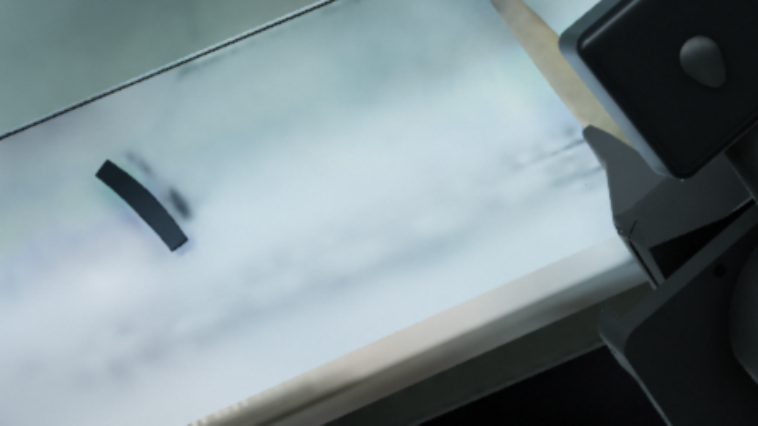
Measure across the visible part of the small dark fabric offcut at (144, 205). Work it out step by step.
True span ≈ 3.4 cm
Edges: (102, 164), (183, 243)
Span in the image = √((183 − 102)² + (243 − 164)²) = 113 px
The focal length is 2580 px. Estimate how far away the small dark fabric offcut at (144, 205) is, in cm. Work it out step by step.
Depth = focal length × true span ÷ span in the image = 2580 × 3.4 ÷ 113 = 77.6 cm
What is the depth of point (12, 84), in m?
0.757
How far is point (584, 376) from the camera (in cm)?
149.3
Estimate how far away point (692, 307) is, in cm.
62.3
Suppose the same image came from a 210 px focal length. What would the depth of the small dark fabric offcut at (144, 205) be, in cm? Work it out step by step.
Depth = focal length × true span ÷ span in the image = 210 × 3.4 ÷ 113 = 6.3 cm
